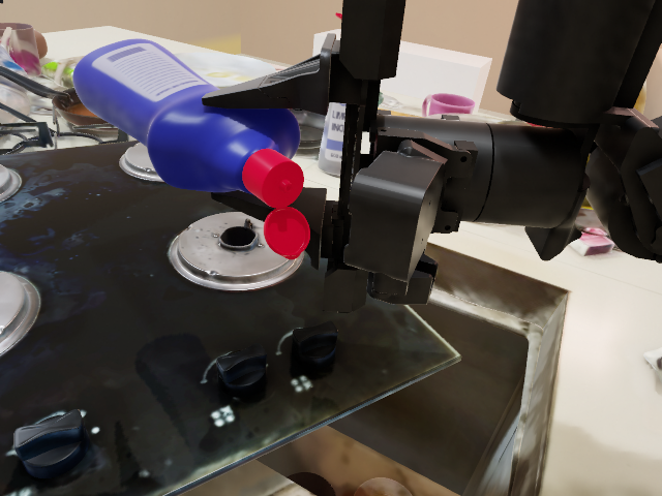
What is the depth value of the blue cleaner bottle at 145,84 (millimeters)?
296 millimetres.
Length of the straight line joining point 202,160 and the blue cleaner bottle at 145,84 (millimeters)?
95 millimetres.
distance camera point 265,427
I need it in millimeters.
308 millimetres.
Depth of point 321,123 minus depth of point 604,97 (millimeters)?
727 millimetres.
